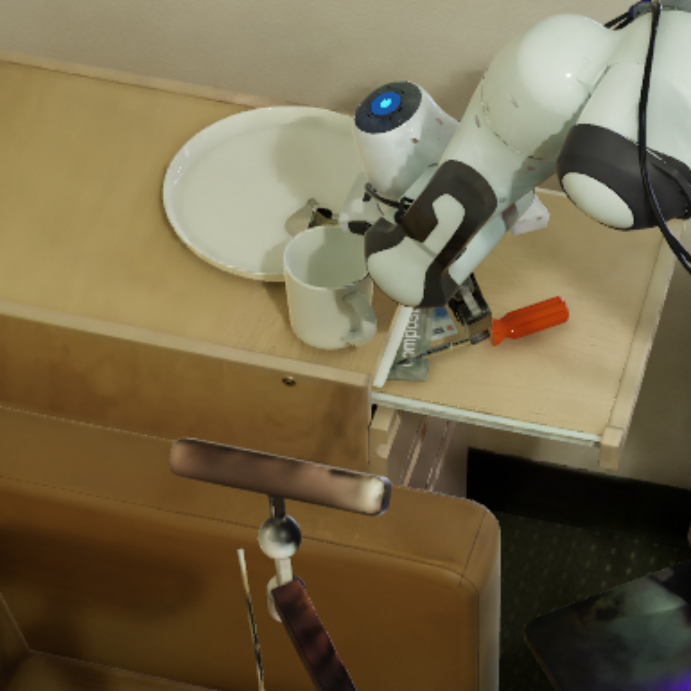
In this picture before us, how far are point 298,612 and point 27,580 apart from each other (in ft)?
2.694

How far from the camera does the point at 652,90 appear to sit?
7.712ft

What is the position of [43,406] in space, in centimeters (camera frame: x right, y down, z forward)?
(-31.9, 6.4, 312.9)

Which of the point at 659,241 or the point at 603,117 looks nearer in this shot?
the point at 603,117

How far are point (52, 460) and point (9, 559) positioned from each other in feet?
0.437

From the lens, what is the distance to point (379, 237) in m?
2.704

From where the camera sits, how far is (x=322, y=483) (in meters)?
2.231

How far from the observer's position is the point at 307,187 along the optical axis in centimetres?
316.4

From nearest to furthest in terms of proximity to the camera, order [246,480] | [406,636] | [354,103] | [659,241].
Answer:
[246,480] → [406,636] → [659,241] → [354,103]

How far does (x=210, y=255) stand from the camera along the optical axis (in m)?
3.092

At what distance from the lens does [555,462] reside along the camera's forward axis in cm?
370.9

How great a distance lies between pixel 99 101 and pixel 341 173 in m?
0.296

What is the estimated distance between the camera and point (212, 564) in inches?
115.59

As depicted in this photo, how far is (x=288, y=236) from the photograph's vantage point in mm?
3113

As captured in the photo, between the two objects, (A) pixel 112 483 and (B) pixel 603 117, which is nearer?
(B) pixel 603 117

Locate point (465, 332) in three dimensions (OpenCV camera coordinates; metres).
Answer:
(0.125, -0.013, 3.070)

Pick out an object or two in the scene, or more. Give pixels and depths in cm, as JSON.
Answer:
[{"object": "screwdriver", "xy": [555, 314], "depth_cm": 305.2}, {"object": "white mug", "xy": [340, 298], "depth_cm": 293.5}]

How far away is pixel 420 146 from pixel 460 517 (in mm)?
386
